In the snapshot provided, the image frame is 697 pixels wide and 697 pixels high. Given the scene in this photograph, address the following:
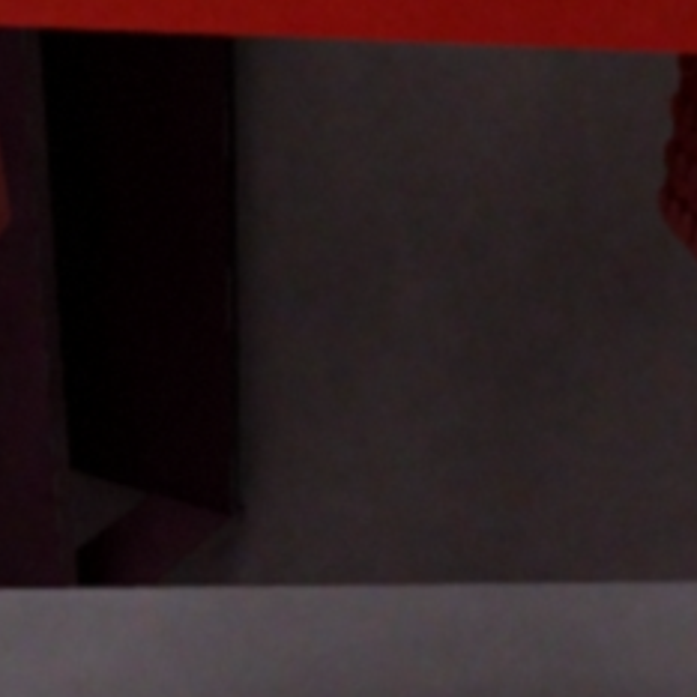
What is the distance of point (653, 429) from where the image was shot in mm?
527

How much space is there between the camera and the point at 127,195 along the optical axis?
2.039 ft

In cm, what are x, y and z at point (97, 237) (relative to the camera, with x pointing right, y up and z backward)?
(-17.5, 7.9, -64.5)

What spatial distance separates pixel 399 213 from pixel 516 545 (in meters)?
0.219

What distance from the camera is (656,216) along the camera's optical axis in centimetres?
48.7

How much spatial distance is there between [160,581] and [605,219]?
1.153 ft

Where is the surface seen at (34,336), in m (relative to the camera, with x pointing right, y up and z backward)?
(-0.157, 0.007, -0.468)

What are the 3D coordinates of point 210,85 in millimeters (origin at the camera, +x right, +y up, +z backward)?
(-85, 164, -563)

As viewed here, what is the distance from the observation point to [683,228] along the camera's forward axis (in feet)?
0.307

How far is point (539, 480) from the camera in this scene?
57.0 cm

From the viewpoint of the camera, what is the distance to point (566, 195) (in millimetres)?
505

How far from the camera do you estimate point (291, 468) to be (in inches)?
25.81

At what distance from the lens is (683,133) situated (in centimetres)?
9.5

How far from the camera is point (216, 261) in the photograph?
1.985 ft

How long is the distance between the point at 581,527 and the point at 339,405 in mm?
169
